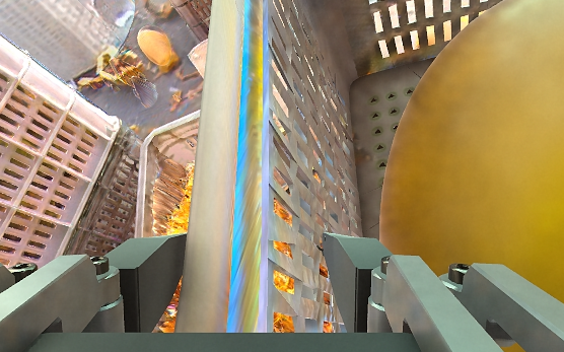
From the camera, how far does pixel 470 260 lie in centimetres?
13.9

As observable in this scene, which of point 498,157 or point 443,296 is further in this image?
point 498,157

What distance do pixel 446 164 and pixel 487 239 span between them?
4.2cm

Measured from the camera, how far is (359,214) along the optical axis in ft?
1.19

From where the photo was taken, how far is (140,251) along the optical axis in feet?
0.29

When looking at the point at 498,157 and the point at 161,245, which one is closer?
the point at 161,245

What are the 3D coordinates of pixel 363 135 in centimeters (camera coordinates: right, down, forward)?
(9.7, -4.8, 40.1)

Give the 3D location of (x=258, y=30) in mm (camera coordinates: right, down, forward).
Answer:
(-12, -70, 163)

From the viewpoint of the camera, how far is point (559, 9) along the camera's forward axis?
168 millimetres

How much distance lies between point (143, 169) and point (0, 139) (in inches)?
7.70

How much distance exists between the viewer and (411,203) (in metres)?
0.18

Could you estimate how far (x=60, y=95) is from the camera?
20.54 inches

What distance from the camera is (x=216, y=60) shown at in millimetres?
146

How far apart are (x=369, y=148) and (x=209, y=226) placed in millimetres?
310

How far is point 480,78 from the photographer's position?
17.2 cm

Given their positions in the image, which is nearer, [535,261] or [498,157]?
[535,261]

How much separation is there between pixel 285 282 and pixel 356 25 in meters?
0.30

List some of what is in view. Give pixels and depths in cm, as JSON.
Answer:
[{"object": "pulp crate", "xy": [165, 140], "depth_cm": 62.2}]
